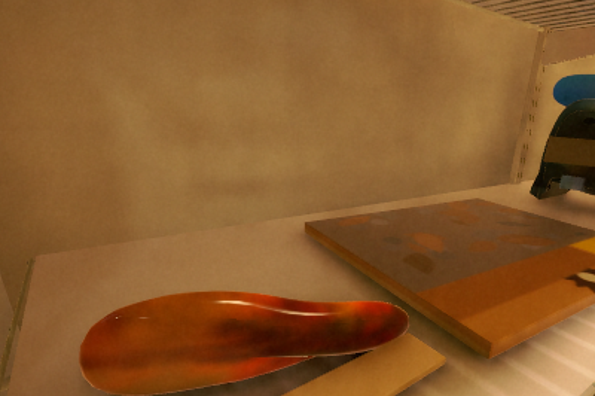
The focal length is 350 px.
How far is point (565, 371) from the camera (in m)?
0.174
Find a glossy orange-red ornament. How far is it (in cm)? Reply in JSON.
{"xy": [167, 323], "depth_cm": 12.3}
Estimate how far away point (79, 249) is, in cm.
28.3
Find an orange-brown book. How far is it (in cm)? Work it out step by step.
Location: (530, 274)
Endpoints: (305, 229), (587, 307)
Apparent size = √((587 − 305)² + (307 − 229)²) = 293 px
Actual size ≈ 22.6 cm
Distance from the camera = focal length × actual size / apparent size = 350 × 22.6 / 293 = 27.0 cm
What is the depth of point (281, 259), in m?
0.283
